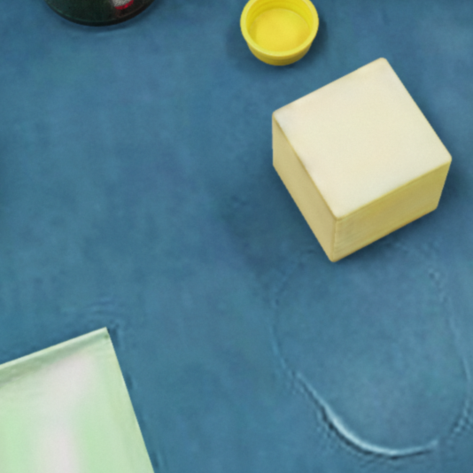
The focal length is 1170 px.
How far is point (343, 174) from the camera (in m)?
0.621
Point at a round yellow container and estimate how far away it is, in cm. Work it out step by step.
Pixel: (291, 31)
Endpoints: (243, 8), (311, 42)
Size in pixels = sqrt((311 - 243)^2 + (42 - 8)^2) = 76 px
Real size ≈ 4.8 cm
Distance = focal length * real size / size in pixels = 1170 * 4.8 / 76 = 73.9 cm
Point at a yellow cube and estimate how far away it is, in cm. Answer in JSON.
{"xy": [350, 135], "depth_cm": 62.8}
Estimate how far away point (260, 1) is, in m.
0.723
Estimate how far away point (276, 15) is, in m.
0.734
